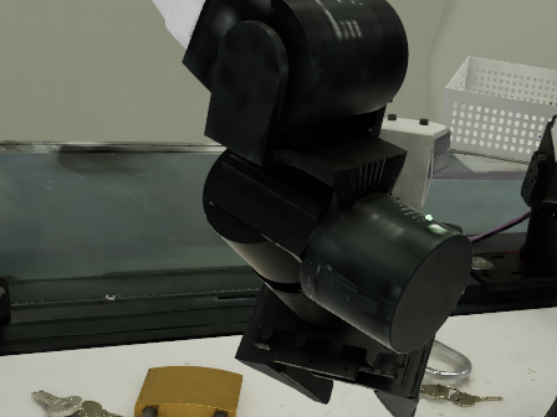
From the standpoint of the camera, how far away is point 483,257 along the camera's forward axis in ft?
3.105

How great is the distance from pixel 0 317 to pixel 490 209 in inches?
25.04

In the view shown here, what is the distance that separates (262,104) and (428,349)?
18.3cm

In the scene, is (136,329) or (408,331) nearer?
(408,331)

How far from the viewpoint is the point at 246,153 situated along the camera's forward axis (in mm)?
394

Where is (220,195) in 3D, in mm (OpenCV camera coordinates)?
(-25, -6, 427)

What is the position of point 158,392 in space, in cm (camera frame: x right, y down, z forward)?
(-8.1, 12.8, 67.6)

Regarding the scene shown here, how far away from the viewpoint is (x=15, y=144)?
1.265m

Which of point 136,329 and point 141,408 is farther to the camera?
point 136,329

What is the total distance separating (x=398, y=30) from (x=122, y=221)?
2.170 feet

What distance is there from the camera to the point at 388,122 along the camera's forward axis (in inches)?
21.16

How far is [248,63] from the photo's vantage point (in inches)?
15.07

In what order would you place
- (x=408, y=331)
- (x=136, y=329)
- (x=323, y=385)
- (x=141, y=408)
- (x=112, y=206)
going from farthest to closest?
(x=112, y=206), (x=136, y=329), (x=141, y=408), (x=323, y=385), (x=408, y=331)

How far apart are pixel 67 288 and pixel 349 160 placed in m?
0.525

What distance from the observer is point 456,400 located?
2.352ft

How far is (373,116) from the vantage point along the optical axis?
17.23 inches

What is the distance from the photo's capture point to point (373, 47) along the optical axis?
39.8 centimetres
